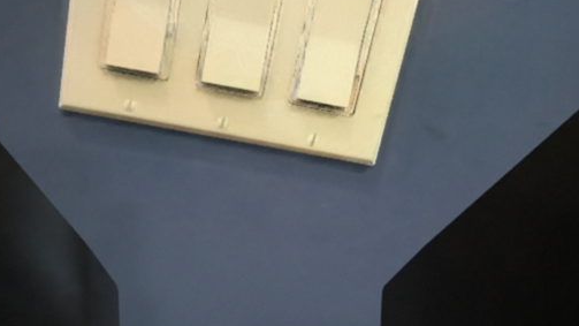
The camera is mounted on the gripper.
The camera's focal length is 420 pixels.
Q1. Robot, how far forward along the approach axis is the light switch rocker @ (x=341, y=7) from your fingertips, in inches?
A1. about 5.3 inches

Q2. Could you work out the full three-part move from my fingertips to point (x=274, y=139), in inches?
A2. right: 0.8 inches, up: 0.5 inches and forward: 5.6 inches

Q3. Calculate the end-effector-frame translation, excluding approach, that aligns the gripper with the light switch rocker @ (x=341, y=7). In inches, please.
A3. right: 1.9 inches and up: 2.9 inches

